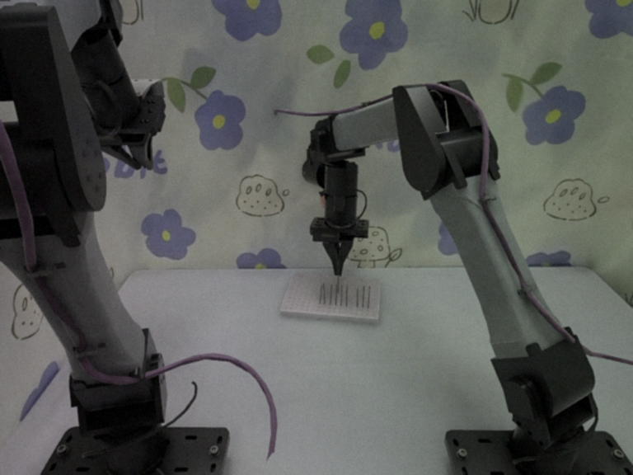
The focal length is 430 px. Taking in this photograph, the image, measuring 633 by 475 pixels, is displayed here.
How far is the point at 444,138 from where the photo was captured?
0.47 metres

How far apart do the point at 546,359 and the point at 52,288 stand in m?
0.45

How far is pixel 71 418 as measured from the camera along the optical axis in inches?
23.05

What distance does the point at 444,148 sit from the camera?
46.4 cm

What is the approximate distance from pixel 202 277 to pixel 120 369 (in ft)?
1.59

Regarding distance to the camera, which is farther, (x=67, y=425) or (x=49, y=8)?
(x=67, y=425)

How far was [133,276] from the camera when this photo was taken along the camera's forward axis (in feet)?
2.93

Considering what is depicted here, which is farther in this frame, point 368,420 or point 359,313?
point 359,313

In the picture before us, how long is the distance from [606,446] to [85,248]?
58.9 cm

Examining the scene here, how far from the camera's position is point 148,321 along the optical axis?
0.77 meters

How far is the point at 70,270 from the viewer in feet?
1.04

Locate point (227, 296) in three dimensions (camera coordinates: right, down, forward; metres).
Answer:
(-0.174, 0.115, 0.831)

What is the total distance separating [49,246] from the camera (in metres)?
0.30

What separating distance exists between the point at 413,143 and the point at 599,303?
0.58 m

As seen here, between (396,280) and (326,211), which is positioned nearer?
(326,211)

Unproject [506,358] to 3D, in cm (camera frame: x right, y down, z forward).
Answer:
(20.1, 12.8, 45.2)

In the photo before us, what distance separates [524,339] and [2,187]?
0.45 m

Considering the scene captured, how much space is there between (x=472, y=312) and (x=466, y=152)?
1.324 feet

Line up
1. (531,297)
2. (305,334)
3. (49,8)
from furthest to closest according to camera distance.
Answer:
1. (305,334)
2. (531,297)
3. (49,8)

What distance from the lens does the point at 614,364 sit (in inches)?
26.36

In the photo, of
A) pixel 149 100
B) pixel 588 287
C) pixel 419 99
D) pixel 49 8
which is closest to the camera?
pixel 49 8

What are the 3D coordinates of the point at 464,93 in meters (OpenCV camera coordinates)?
(0.175, -0.171, 0.506)

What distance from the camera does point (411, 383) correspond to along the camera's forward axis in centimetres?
63.8
